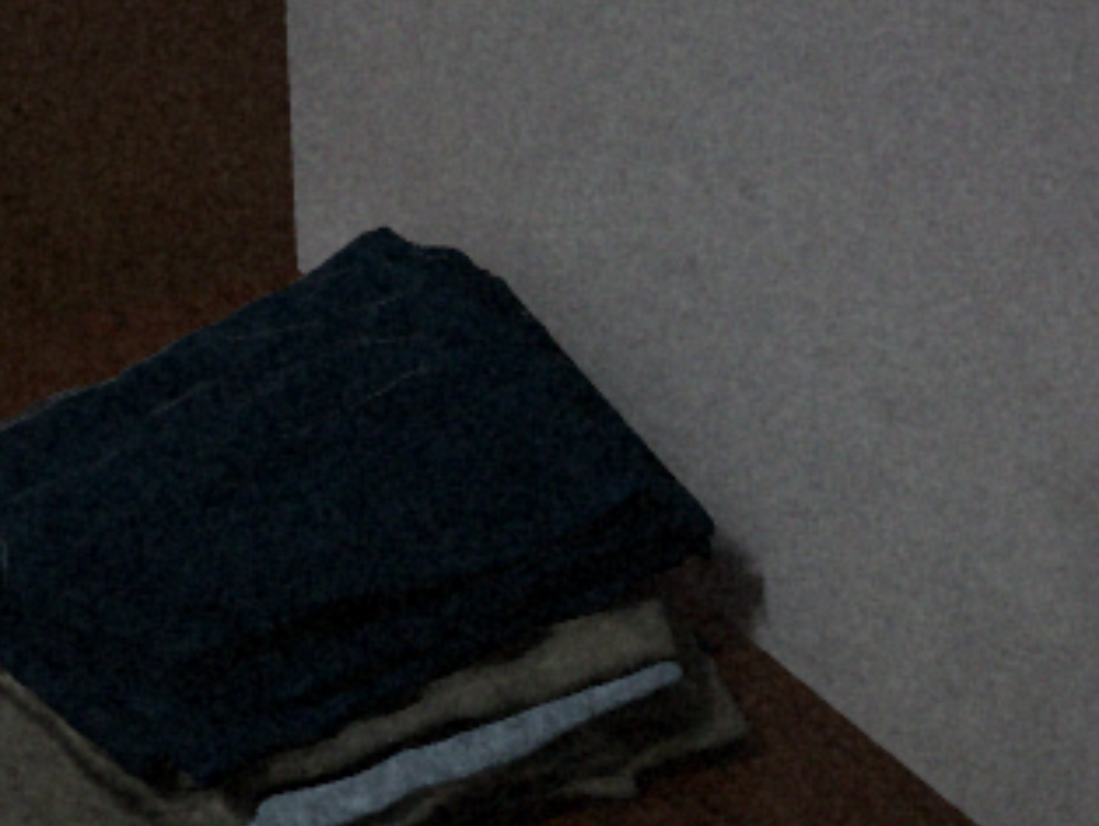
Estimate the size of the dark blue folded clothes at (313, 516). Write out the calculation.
Real size ≈ 27.0 cm
Edges: (14, 679), (581, 371)
Size in pixels = √((581 − 14)² + (679 − 371)²) = 645 px
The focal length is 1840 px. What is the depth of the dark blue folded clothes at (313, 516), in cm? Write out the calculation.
Depth = focal length × real size ÷ size in pixels = 1840 × 27.0 ÷ 645 = 77.0 cm
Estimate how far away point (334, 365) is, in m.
0.795
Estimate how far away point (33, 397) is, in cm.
103.0
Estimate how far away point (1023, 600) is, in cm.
63.2
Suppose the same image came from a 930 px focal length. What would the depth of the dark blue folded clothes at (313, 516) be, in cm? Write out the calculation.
Depth = focal length × real size ÷ size in pixels = 930 × 27.0 ÷ 645 = 38.9 cm
